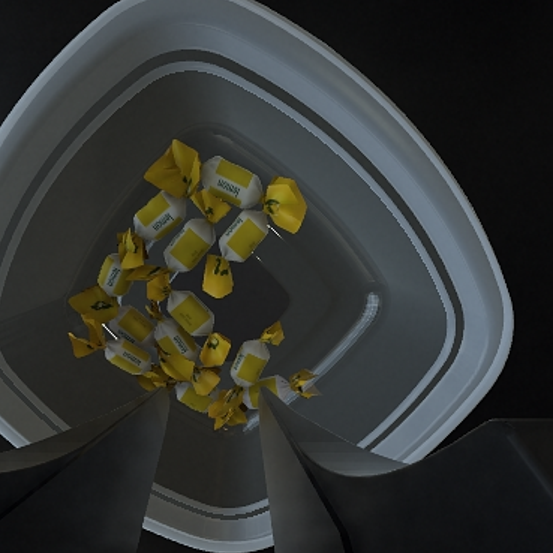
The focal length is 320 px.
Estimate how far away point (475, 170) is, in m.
0.139
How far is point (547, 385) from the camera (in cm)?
17.1
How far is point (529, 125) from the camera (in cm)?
13.2
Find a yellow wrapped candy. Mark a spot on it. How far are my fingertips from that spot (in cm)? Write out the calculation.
Where the fingertips would meet: pixel (212, 395), depth ≈ 13.0 cm
Yellow wrapped candy: pixel (258, 358), depth ≈ 15.9 cm
Ahead = object depth - fingertip depth = 15.9 - 13.0 = 2.9 cm
Right of the fingertips ≈ 2.0 cm
Down from the fingertips ≈ -1.0 cm
Total distance = √(ahead² + right² + down²) = √(2.9² + 2.0² + (-1.0)²) = 3.7 cm
